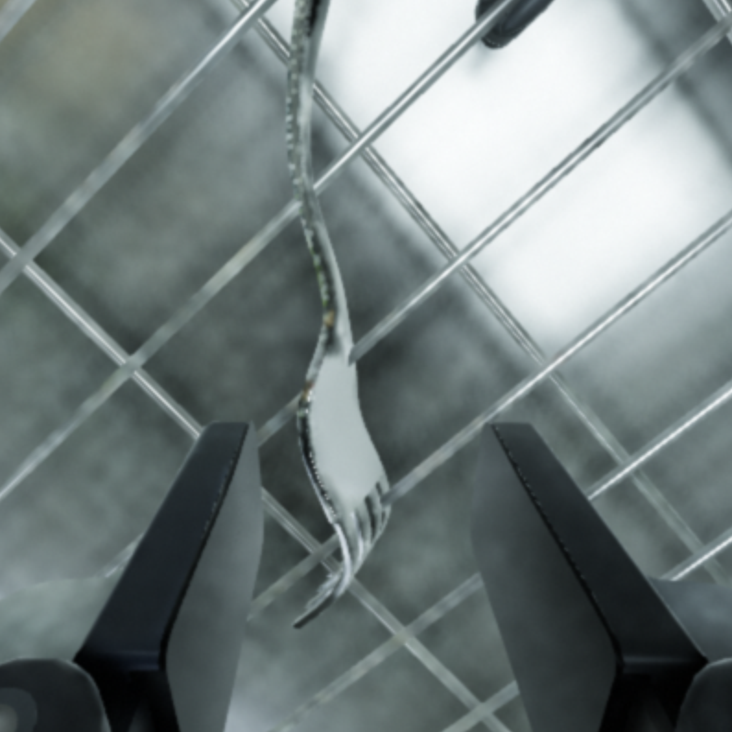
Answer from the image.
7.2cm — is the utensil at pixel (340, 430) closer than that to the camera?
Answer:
No.
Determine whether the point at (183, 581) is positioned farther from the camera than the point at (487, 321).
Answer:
No.
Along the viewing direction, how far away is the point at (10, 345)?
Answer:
11.4cm.
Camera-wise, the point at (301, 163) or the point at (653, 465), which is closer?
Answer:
The point at (301, 163).
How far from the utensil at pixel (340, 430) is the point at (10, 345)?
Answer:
8.6cm.
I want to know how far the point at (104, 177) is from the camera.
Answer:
8.5cm.
